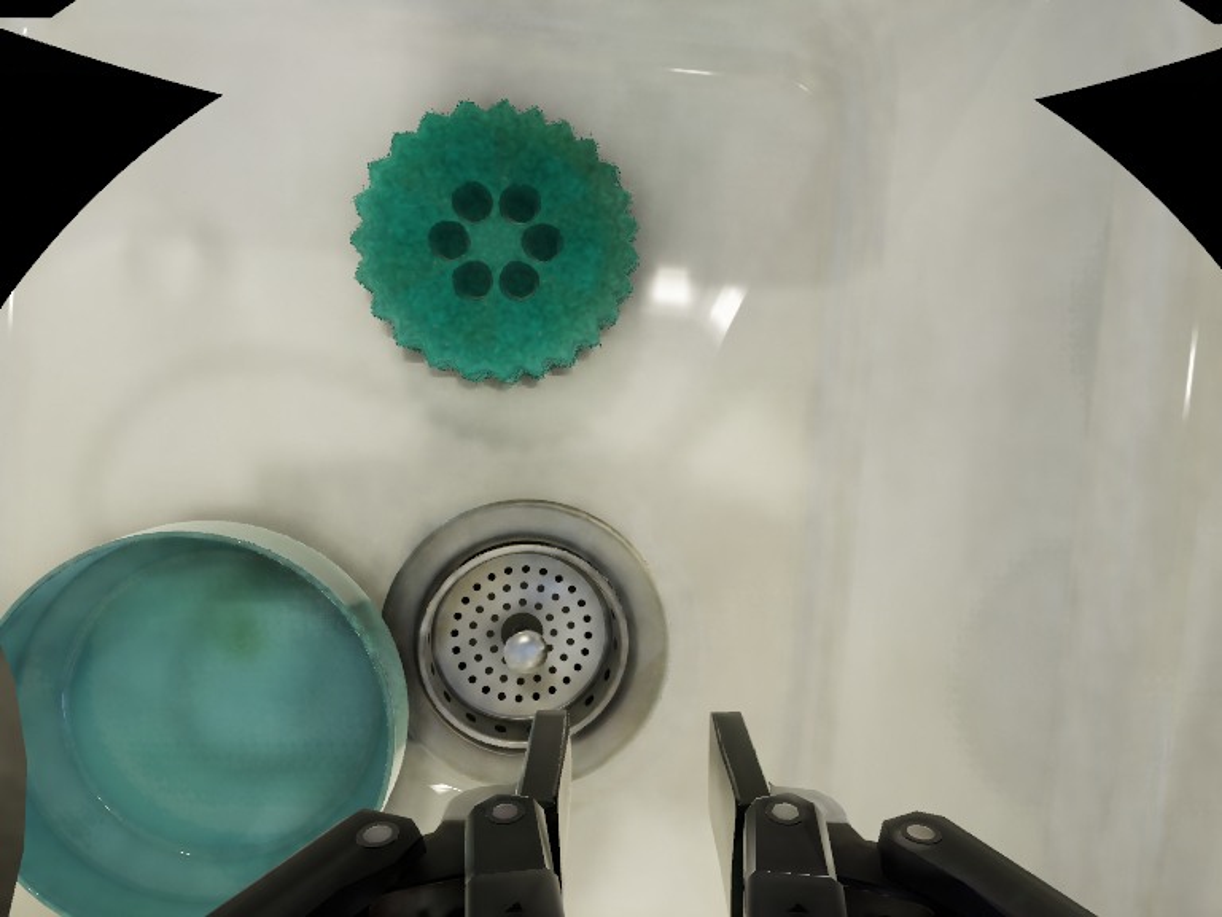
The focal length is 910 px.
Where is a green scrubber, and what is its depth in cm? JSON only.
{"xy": [494, 198], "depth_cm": 31.1}
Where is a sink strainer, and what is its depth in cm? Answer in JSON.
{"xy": [502, 618], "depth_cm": 37.3}
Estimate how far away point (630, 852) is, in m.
0.364
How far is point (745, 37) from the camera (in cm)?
34.2
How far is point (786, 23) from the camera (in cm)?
33.8
